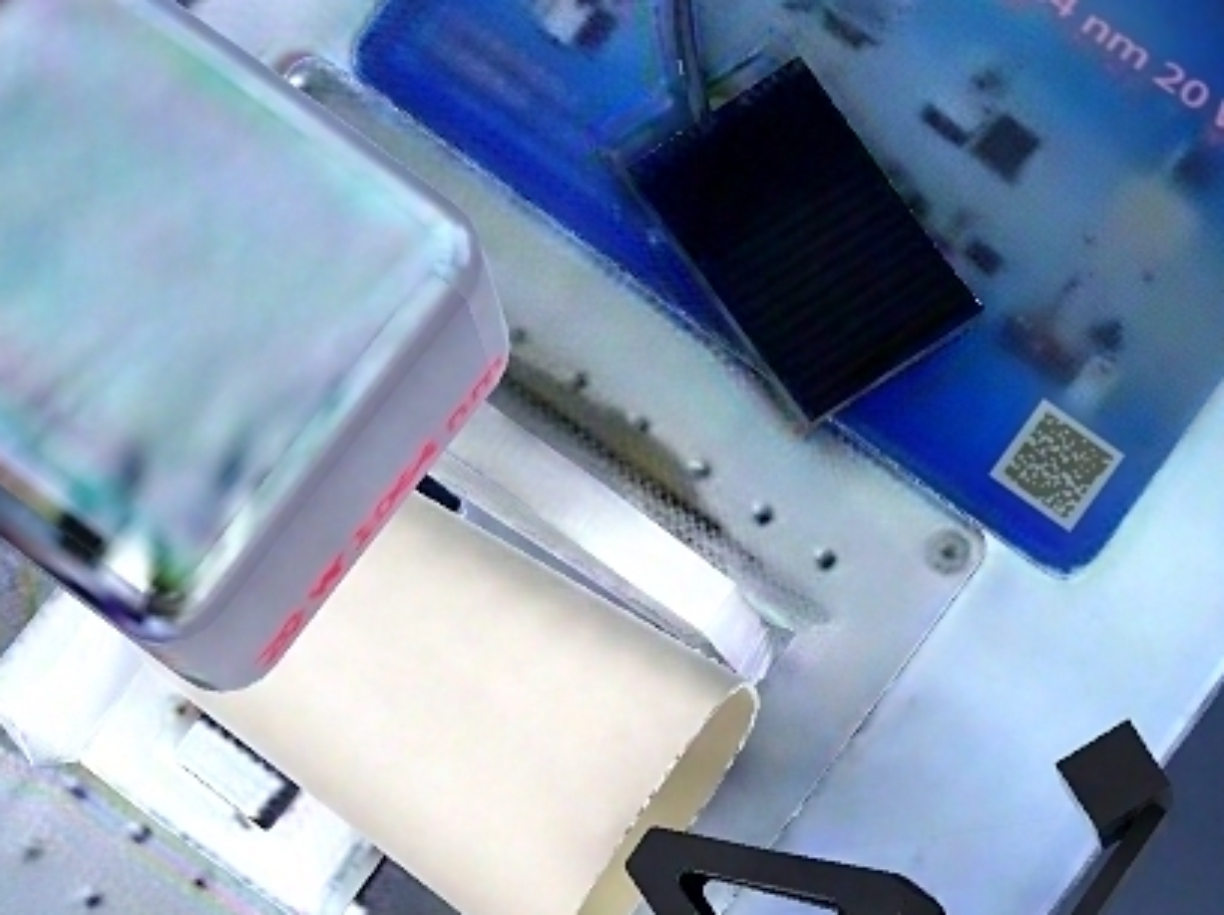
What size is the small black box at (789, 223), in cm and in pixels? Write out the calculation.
Actual size: about 10.3 cm
Opposite edges: (709, 113), (897, 371)
Size in the image = sqrt((897 - 709)^2 + (371 - 113)^2) = 319 px
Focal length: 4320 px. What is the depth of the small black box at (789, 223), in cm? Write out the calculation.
Depth = focal length * actual size / size in the image = 4320 * 10.3 / 319 = 139.5 cm
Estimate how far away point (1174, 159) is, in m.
1.380
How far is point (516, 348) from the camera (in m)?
1.380
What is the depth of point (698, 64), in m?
1.375
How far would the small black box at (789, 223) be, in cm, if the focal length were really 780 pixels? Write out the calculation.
Depth = focal length * actual size / size in the image = 780 * 10.3 / 319 = 25.2 cm
